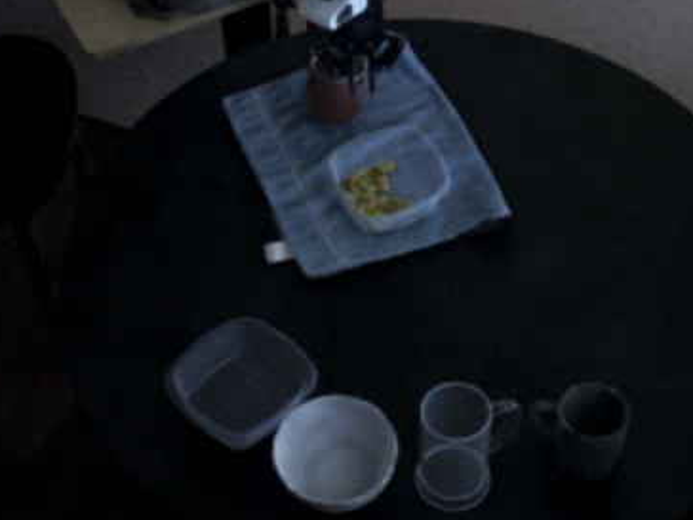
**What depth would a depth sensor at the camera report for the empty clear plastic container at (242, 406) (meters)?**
1.91

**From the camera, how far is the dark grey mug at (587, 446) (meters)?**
1.75

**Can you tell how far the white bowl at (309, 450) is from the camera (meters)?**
1.85

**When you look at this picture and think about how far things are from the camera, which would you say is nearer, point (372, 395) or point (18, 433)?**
point (372, 395)

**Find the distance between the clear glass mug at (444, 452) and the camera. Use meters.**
1.71

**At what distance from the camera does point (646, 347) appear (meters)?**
1.96

